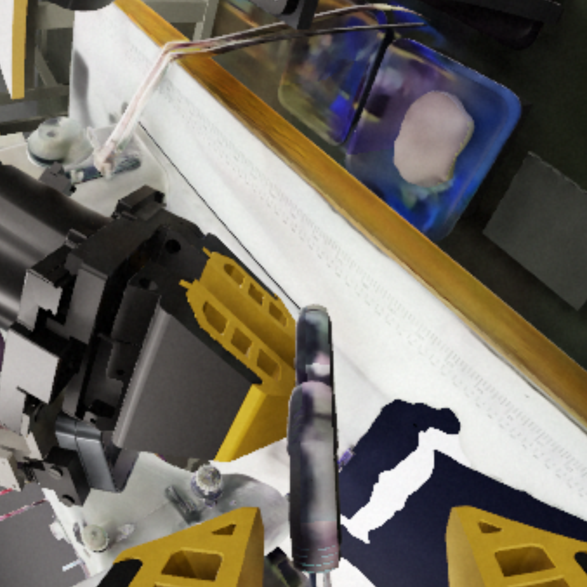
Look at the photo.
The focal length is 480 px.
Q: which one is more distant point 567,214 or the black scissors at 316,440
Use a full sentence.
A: Of point 567,214 and the black scissors at 316,440, the camera is farther from point 567,214.
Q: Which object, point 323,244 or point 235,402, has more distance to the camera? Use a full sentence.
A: Between point 235,402 and point 323,244, the one that lies farther from the camera is point 323,244.
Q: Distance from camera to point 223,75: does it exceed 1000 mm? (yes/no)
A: No
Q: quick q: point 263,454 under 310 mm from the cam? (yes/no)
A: No
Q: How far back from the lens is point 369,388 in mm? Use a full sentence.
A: The distance between the lens and point 369,388 is 371 mm.
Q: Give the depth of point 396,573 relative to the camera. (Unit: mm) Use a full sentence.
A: The z-distance from the camera to point 396,573 is 452 mm.
